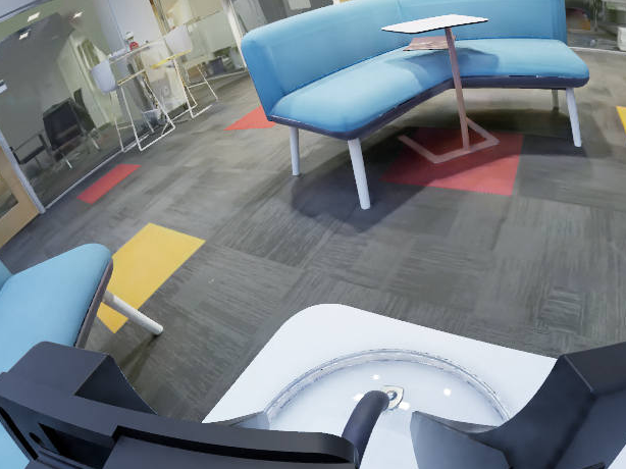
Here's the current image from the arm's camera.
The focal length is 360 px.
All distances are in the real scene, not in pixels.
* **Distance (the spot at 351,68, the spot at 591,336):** 1.55 metres
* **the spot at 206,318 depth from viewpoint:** 1.22 metres
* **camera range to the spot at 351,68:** 1.64 metres
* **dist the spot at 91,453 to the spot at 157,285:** 1.58 metres
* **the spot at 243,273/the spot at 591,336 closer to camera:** the spot at 591,336
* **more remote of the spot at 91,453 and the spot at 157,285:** the spot at 157,285
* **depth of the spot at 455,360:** 0.22 metres
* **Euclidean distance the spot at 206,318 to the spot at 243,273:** 0.23 metres
